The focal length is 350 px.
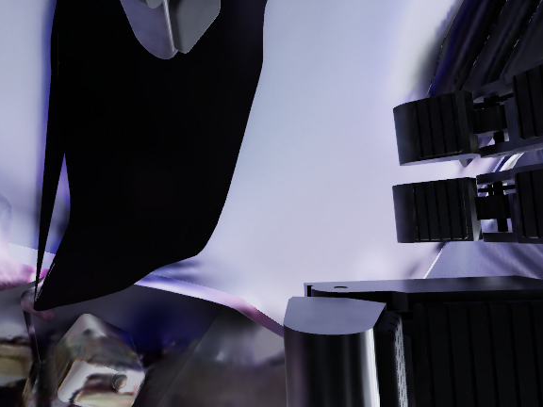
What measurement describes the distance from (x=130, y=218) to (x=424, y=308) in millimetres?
173

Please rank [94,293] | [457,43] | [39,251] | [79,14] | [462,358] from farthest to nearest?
1. [457,43]
2. [94,293]
3. [39,251]
4. [79,14]
5. [462,358]

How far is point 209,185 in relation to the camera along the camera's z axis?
0.224 meters

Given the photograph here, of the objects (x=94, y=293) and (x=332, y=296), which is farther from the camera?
(x=94, y=293)

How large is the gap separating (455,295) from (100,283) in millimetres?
193

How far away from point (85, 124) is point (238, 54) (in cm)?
9.5

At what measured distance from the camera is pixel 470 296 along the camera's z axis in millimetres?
70

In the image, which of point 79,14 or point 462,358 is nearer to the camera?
point 462,358

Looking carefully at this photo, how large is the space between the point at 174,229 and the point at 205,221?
0.021m

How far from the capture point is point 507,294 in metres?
0.070

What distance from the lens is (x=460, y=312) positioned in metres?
0.067

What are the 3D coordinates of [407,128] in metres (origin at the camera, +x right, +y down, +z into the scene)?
(0.050, -0.028, 0.138)

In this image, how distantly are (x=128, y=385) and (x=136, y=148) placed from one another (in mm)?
1033

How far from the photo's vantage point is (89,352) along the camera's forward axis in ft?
3.005

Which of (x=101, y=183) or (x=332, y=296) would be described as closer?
(x=332, y=296)

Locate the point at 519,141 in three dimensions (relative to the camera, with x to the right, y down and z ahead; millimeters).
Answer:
(78, -20, 120)

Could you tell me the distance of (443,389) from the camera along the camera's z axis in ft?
0.216

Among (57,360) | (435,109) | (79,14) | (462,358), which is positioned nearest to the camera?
(462,358)

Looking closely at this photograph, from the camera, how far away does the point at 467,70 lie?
32.8 centimetres

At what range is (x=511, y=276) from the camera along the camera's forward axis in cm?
8.9

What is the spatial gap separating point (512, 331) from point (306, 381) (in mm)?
44

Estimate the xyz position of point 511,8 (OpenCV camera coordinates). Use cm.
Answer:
(20.3, -16.7, 32.2)

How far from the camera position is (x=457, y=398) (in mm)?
66
